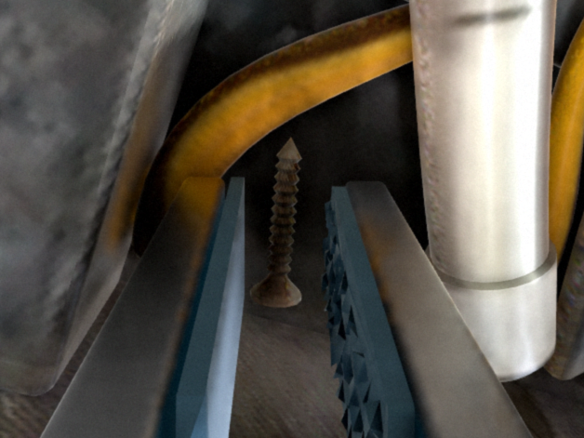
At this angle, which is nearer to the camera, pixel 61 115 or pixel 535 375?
pixel 61 115

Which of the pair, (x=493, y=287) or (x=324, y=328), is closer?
(x=493, y=287)

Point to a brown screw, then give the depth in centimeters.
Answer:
(279, 248), 10.1 centimeters

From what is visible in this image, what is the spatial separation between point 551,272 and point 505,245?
1.2 cm

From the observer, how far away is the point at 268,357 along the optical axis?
11.3 cm

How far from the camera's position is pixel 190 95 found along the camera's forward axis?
10.2cm

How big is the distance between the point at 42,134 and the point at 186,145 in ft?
0.09

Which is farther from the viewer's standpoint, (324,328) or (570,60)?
(324,328)

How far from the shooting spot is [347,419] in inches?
2.56

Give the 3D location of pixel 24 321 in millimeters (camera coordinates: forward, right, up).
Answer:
(80, -34, -13)

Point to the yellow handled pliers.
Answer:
(264, 107)

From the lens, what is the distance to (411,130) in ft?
0.36

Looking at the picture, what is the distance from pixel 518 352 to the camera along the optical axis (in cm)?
10.1

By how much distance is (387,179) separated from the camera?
0.11 m

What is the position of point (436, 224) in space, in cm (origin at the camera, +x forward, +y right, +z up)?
(9.7, 2.3, -0.1)

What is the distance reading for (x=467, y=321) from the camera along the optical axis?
10.0 cm

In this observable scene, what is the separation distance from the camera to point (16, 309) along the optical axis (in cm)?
7.9

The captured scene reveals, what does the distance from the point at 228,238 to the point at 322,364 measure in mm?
56
